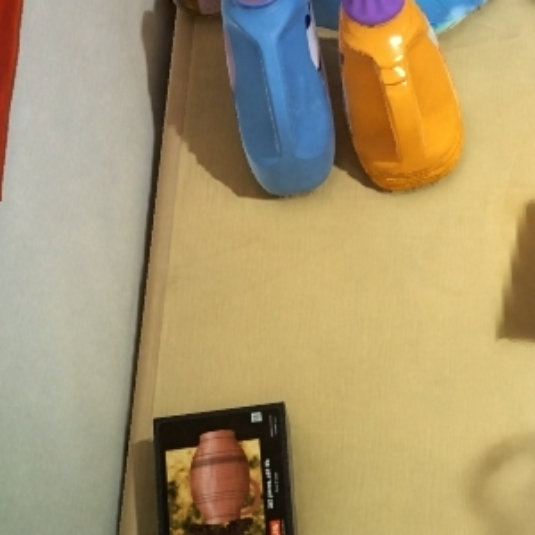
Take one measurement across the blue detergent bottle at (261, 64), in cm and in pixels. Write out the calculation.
Actual span ≈ 10.5 cm
Edges: (228, 71), (320, 54)
Span in pixels = √((320 - 228)² + (71 - 54)²) = 94 px
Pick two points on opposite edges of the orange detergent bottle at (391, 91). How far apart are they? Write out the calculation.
Actual span ≈ 12.5 cm
Edges: (344, 104), (451, 77)
Span in pixels = √((451 - 344)² + (104 - 77)²) = 110 px
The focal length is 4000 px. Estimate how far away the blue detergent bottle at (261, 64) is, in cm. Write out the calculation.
Depth = focal length × actual span / span in pixels = 4000 × 10.5 / 94 = 446.8 cm
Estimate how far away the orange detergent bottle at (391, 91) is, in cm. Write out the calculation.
Depth = focal length × actual span / span in pixels = 4000 × 12.5 / 110 = 454.5 cm
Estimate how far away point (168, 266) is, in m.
4.533
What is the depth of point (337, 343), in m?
4.459
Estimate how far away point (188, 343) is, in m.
4.474
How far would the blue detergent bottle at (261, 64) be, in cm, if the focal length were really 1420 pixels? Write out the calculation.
Depth = focal length × actual span / span in pixels = 1420 × 10.5 / 94 = 158.6 cm
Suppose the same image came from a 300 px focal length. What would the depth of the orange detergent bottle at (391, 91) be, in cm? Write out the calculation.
Depth = focal length × actual span / span in pixels = 300 × 12.5 / 110 = 34.1 cm
